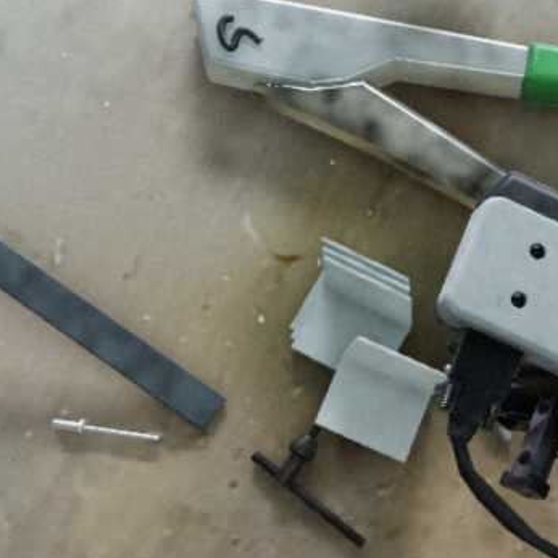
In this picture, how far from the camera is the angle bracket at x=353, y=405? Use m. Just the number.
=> 0.758
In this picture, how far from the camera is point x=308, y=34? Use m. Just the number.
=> 0.814
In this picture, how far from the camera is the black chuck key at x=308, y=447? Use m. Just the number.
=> 0.751
